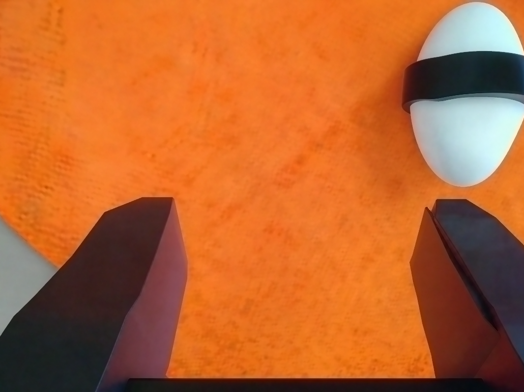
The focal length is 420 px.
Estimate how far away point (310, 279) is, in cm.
15.6
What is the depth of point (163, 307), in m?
0.077
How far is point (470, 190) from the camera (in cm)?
16.3
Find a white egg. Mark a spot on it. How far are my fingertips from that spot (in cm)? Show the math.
Where the fingertips would meet: pixel (299, 222), depth ≈ 9.3 cm
White egg: pixel (470, 124), depth ≈ 12.0 cm
Ahead = object depth − fingertip depth = 12.0 − 9.3 = 2.7 cm
Right of the fingertips ≈ 5.0 cm
Down from the fingertips ≈ -2.6 cm
Total distance = √(ahead² + right² + down²) = √(2.7² + 5.0² + (-2.6)²) = 6.2 cm
